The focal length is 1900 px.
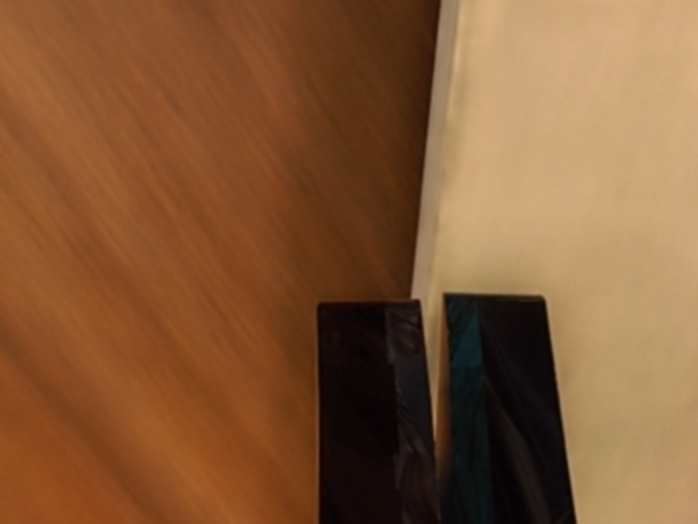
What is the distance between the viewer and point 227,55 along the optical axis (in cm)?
15.4

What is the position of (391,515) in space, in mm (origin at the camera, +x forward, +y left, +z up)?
(113, -3, -15)

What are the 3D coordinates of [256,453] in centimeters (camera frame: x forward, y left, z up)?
(18.2, 0.9, -1.8)

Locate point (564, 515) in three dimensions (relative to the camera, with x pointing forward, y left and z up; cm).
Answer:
(11.4, -1.3, -1.5)

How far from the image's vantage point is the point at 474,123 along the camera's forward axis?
0.459 ft

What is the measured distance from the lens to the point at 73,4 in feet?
0.495

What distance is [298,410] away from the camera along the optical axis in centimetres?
17.8

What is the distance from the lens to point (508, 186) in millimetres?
143

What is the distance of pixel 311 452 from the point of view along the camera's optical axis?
0.181m

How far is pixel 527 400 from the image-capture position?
0.121 meters

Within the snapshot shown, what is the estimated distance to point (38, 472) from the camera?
0.183m

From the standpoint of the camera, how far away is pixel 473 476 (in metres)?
0.116
